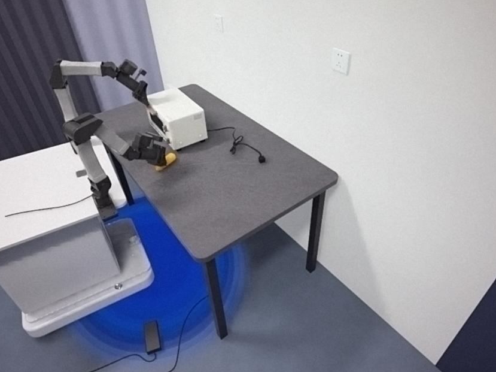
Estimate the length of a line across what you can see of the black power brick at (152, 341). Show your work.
Physical size ≈ 16.2 cm
Endpoints: (150, 321), (154, 352)
Size in pixels = √((154 - 150)² + (352 - 321)²) = 31 px
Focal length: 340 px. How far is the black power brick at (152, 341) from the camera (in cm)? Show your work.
Depth = focal length × physical size / size in pixels = 340 × 16.2 / 31 = 177.7 cm
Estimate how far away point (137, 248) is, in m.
2.115
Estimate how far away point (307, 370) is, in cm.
166.2
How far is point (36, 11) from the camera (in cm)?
236.2
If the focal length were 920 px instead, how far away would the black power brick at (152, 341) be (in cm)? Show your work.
Depth = focal length × physical size / size in pixels = 920 × 16.2 / 31 = 480.8 cm
